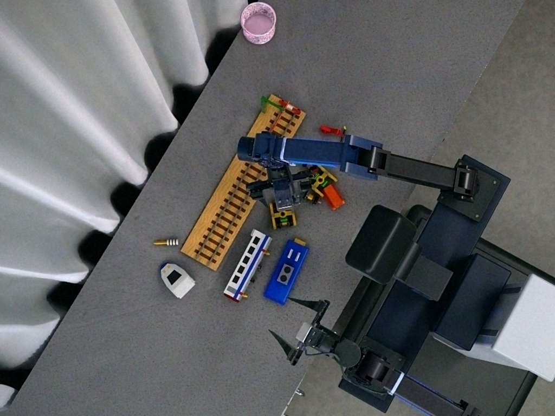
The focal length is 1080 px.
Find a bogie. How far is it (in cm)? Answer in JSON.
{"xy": [286, 213], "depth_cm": 280.9}
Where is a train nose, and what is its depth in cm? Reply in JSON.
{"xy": [178, 286], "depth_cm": 276.9}
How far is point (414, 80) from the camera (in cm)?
287.7
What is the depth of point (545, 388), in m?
3.590
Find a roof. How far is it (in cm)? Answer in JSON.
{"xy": [297, 259], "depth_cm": 278.5}
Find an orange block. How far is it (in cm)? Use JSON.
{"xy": [330, 195], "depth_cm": 282.2}
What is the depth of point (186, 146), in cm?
286.0
